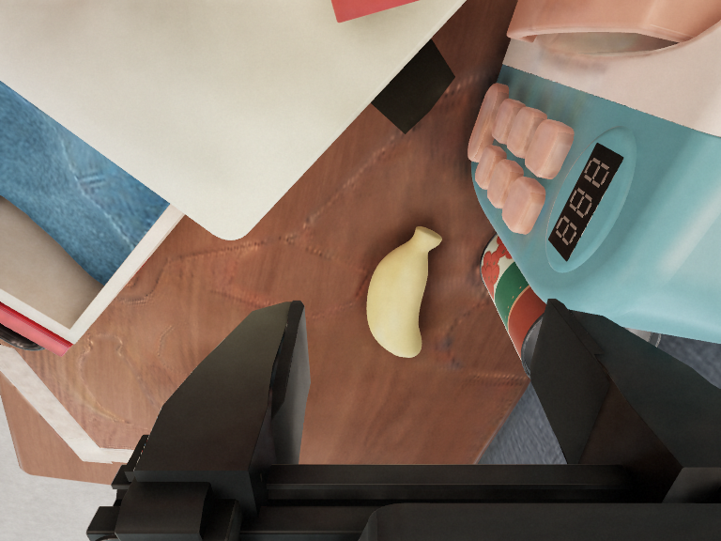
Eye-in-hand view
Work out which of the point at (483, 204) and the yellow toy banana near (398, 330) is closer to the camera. point at (483, 204)
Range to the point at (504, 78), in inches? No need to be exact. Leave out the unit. 8
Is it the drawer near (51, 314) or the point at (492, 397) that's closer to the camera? drawer near (51, 314)
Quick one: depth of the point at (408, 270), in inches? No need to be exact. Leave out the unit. 10
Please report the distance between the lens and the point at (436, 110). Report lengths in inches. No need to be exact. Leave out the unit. 9
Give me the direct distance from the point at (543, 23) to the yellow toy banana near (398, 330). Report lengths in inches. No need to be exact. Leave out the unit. 7
